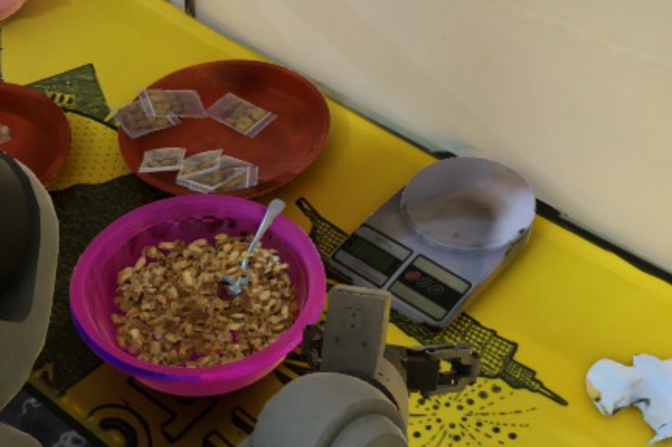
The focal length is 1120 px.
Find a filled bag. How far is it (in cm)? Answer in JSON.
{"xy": [160, 100], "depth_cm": 136.5}
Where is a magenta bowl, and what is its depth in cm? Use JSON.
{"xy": [168, 224], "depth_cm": 118.0}
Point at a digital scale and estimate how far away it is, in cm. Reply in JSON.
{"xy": [458, 205], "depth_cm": 124.0}
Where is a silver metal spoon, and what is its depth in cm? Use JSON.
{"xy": [225, 284], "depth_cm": 114.1}
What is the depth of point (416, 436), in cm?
107.5
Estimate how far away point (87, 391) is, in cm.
111.3
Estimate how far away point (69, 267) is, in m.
1.224
